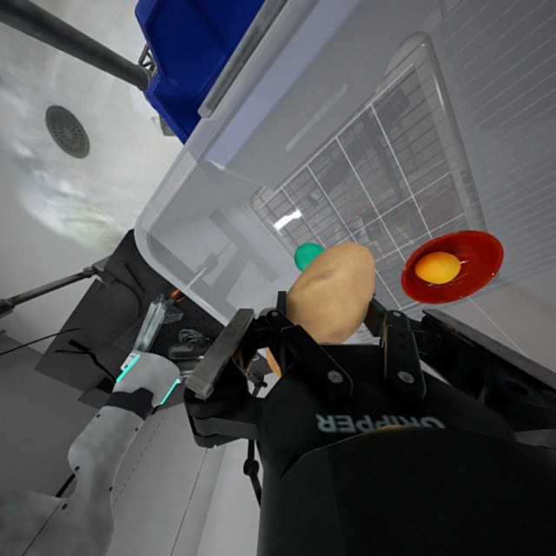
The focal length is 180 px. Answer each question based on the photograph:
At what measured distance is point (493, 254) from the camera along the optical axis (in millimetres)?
321

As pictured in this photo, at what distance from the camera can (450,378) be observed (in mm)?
94

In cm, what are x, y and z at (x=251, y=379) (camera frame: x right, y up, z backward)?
(-9.8, -37.4, -65.6)

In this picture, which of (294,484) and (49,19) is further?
(49,19)

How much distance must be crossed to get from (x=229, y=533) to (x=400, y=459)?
1638 millimetres

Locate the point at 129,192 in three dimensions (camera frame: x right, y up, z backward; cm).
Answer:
(-93.7, 53.8, -111.5)

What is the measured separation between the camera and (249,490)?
1033mm

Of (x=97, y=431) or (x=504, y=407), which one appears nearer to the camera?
(x=504, y=407)

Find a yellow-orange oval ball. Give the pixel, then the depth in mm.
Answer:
(446, 268), 328 mm

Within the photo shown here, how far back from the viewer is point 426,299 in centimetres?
38.3

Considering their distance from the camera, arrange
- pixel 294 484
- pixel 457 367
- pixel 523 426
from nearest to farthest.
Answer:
pixel 294 484 < pixel 523 426 < pixel 457 367

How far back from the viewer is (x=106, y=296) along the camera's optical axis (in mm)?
526

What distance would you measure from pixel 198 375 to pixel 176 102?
39.0 centimetres

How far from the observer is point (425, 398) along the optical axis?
0.063 m

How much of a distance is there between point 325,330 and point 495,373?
8.1 centimetres

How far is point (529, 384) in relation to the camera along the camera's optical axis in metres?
0.065

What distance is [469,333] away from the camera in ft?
0.287

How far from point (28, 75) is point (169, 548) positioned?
2696 millimetres
